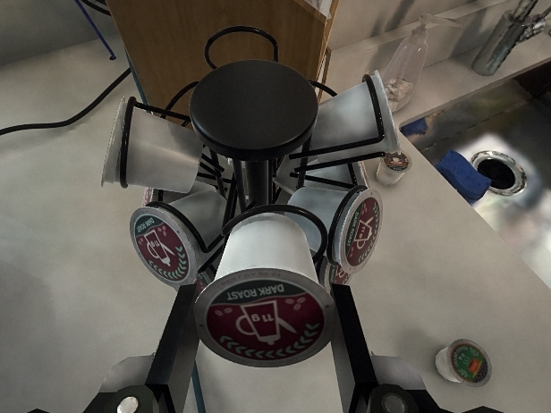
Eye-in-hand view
Which of these two is further from the camera: the white coffee pod at (262, 320), the faucet at (495, 51)?
The faucet is the more distant one.
Compared to the black coffee pod rack at (271, 122), how much farther from the lens is the spot at (105, 92) in metres?
Just about 0.475 m.
What distance is the spot at (108, 181) from the camera at in metres?
I'd estimate 0.170 m.
which one is more distant the blue sponge at (463, 176) or the spot at (164, 150)
The blue sponge at (463, 176) is the farther one.
Between the spot at (176, 80) and the spot at (360, 204), which is at greater depth?
The spot at (176, 80), I'd say.
